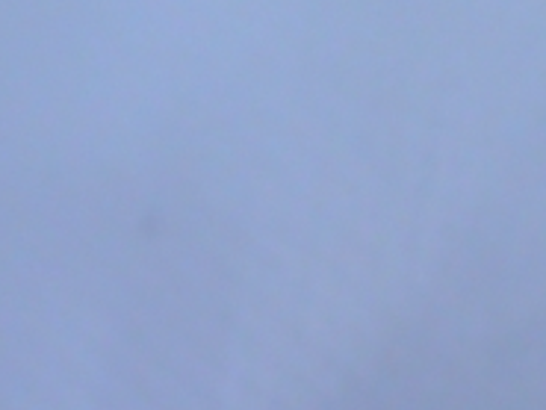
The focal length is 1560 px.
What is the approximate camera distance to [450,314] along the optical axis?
0.390ft

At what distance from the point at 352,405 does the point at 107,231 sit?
2.3 cm

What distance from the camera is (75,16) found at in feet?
0.383

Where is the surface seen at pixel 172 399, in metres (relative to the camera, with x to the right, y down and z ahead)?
(-0.008, 0.015, 0.121)

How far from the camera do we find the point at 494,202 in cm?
11.7

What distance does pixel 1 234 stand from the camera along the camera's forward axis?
120 millimetres

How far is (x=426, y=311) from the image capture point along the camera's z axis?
11.9 centimetres

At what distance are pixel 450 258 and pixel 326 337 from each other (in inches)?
0.44

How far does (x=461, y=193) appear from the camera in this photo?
117 millimetres

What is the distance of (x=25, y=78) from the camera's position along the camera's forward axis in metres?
0.118

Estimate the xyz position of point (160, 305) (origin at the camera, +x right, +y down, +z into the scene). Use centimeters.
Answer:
(-0.9, 0.8, 12.0)

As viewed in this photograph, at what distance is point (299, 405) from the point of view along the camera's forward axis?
120mm

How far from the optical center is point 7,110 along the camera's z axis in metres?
0.118

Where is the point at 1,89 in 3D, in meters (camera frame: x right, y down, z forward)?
(-0.021, -0.009, 0.118)
